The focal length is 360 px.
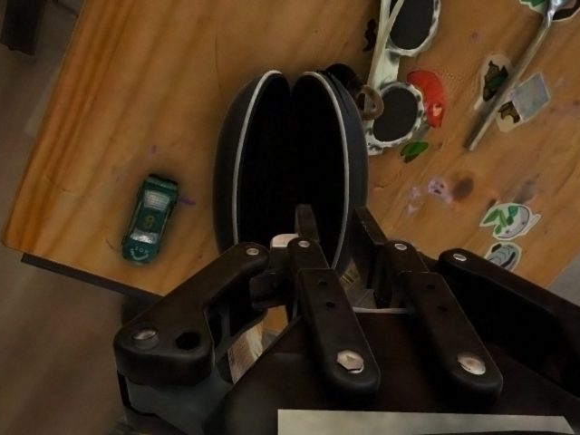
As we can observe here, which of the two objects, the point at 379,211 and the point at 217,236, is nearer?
the point at 217,236

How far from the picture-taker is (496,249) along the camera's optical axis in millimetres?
375

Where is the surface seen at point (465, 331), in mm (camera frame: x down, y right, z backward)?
(27, 41, -87)

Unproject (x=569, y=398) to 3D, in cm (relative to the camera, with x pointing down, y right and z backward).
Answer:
(3.8, 5.9, -7.9)

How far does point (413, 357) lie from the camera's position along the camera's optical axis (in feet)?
0.283

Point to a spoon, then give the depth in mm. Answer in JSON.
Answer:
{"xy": [480, 124], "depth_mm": 303}

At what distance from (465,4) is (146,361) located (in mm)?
302

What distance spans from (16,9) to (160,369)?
3.680 ft

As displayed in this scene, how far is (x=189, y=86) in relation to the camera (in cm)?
23.7

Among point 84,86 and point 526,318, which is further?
point 84,86

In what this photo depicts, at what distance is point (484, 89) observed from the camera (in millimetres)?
295

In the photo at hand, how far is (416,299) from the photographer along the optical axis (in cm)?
9.7

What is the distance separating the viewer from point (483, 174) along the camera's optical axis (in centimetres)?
33.0

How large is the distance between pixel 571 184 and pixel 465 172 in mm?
122

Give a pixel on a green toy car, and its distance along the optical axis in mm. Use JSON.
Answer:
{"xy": [148, 235], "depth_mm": 254}

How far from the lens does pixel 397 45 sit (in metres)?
0.240

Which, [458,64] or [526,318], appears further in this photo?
[458,64]

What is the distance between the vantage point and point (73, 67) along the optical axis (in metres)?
0.215

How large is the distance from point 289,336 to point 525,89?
0.316 m
